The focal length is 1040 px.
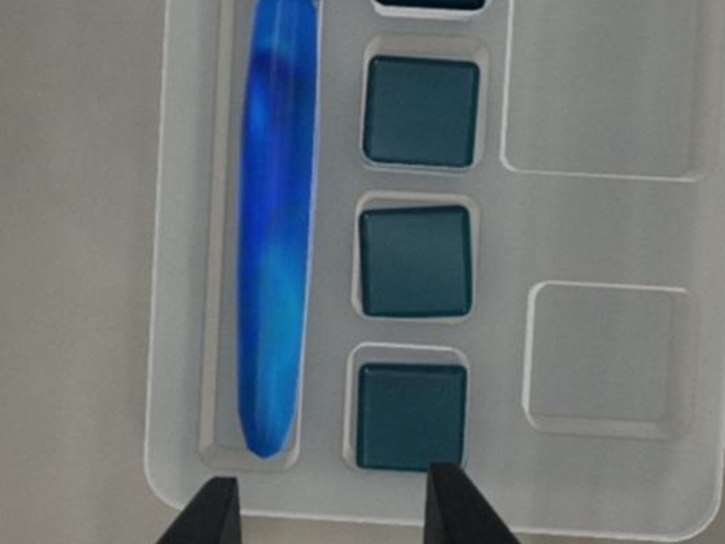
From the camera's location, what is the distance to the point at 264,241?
0.183m

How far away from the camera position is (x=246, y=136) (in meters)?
0.184

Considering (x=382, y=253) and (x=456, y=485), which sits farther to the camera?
(x=382, y=253)

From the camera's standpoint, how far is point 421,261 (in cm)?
18.7

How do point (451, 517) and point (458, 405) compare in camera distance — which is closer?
point (451, 517)

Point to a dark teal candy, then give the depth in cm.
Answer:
(419,118), 18.6 cm

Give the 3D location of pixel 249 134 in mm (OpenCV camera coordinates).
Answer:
(-20, -24, 184)

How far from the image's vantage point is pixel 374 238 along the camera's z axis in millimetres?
187

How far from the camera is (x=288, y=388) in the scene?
18.7 centimetres

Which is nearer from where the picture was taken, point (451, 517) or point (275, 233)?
point (451, 517)

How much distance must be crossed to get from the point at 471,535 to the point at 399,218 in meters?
0.102

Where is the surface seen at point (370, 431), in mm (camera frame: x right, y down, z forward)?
(1, 29, 189)

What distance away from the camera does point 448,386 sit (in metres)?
0.188

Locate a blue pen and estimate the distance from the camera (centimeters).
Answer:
(271, 144), 18.2 centimeters

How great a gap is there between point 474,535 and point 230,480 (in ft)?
0.099

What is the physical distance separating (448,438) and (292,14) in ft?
0.263

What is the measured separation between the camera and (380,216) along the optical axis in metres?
0.187

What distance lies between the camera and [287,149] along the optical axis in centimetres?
18.2

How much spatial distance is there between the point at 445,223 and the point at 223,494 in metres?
0.092
